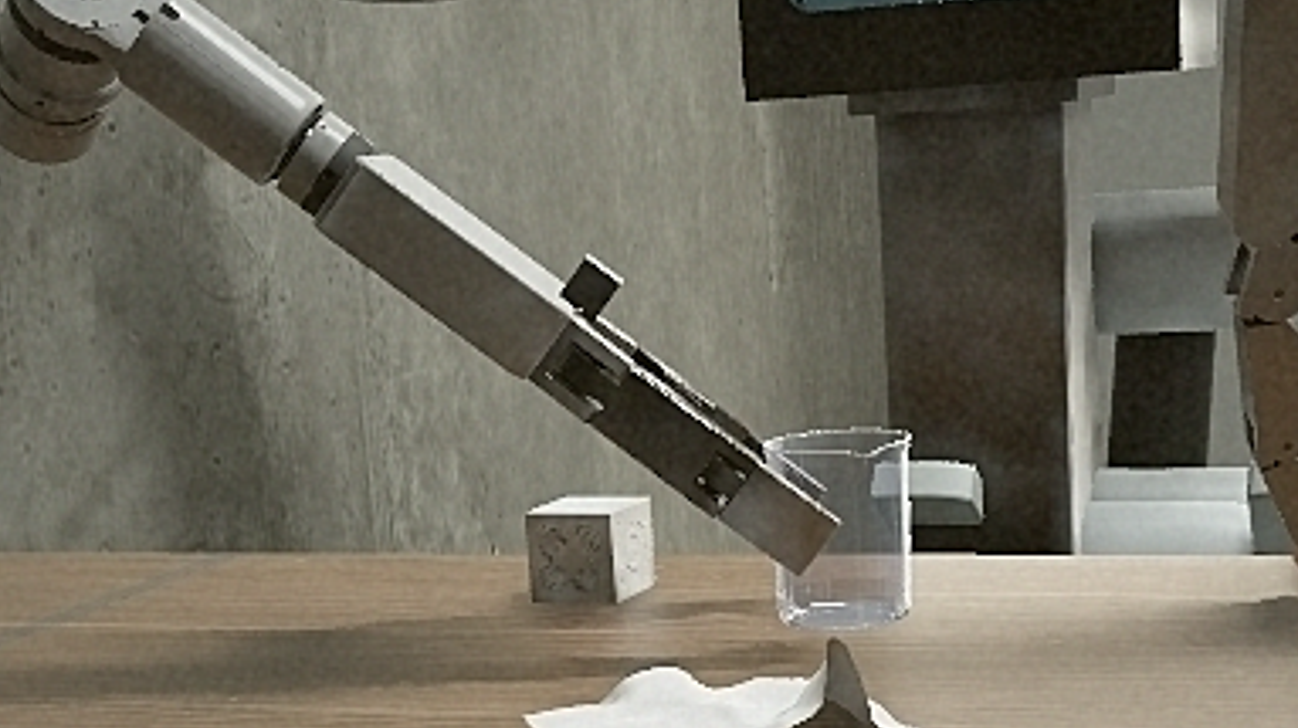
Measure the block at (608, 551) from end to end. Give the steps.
Real size ≈ 7.2 cm
Edges: (528, 551), (654, 551)
Size in pixels = 654 - 528 = 126 px
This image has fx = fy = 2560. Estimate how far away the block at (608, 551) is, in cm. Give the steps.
Depth = focal length × real size / size in pixels = 2560 × 7.2 / 126 = 146.3 cm
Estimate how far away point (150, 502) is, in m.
1.998
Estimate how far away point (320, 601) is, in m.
1.488
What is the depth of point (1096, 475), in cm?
176.3
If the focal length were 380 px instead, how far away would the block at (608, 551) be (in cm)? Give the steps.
Depth = focal length × real size / size in pixels = 380 × 7.2 / 126 = 21.7 cm
